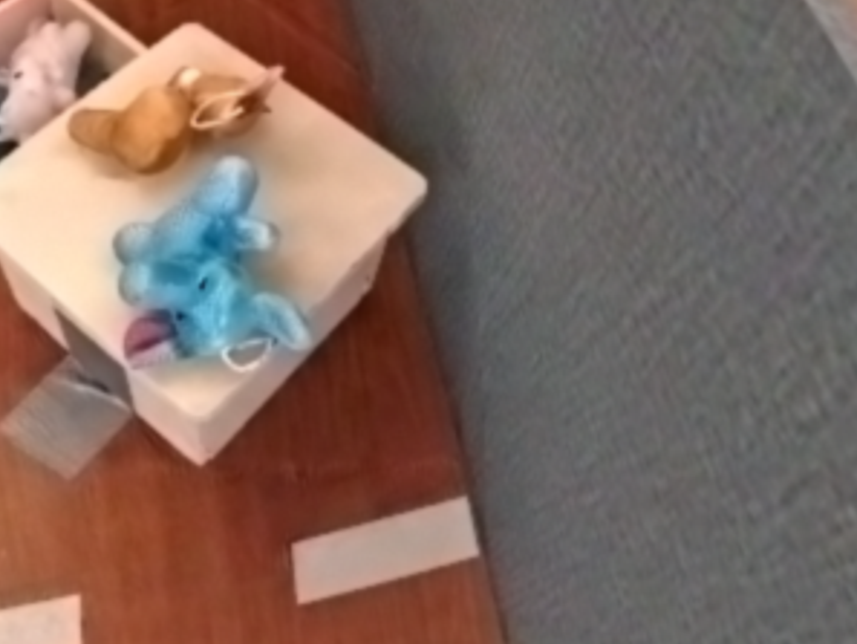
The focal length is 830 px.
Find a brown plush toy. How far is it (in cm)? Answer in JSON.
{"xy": [232, 111], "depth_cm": 33.8}
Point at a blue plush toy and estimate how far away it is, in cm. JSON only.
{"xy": [200, 296], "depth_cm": 29.1}
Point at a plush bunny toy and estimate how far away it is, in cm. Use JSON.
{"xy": [47, 90], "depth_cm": 38.7}
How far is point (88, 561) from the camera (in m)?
0.37
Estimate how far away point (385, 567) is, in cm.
39.2
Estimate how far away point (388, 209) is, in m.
0.35
